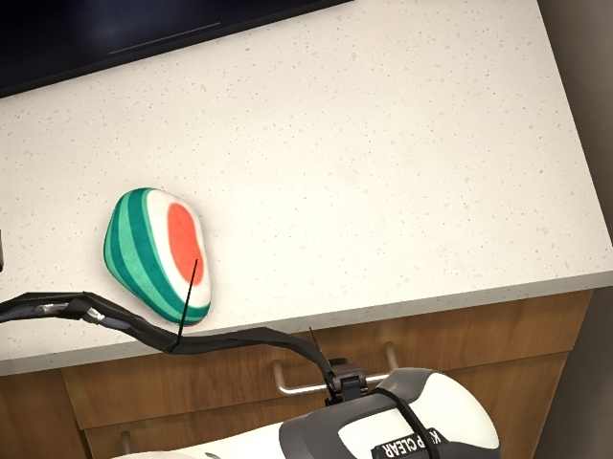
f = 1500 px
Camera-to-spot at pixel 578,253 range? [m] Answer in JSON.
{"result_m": 1.22}
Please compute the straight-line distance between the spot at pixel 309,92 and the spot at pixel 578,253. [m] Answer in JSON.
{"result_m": 0.27}
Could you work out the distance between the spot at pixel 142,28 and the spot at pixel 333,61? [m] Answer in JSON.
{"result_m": 0.17}
